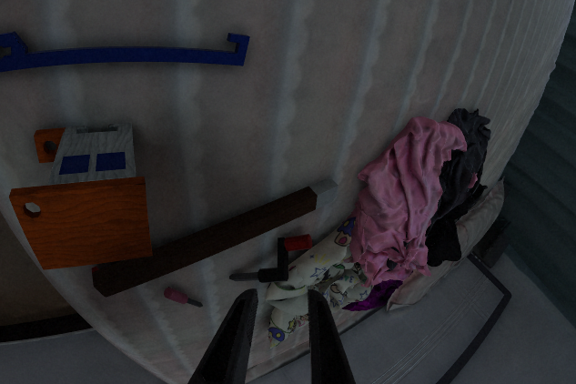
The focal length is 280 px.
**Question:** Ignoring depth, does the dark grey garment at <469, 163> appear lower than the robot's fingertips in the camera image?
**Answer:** no

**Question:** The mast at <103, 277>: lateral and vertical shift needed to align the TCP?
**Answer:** 165 mm left, then 56 mm down

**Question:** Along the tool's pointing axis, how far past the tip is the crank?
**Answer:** 137 mm

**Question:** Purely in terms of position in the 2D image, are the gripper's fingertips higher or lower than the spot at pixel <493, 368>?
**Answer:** higher

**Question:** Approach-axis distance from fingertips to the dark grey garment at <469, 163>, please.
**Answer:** 287 mm

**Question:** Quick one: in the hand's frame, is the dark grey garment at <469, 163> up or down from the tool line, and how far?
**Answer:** 45 mm down

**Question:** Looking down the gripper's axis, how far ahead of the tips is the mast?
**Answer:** 44 mm

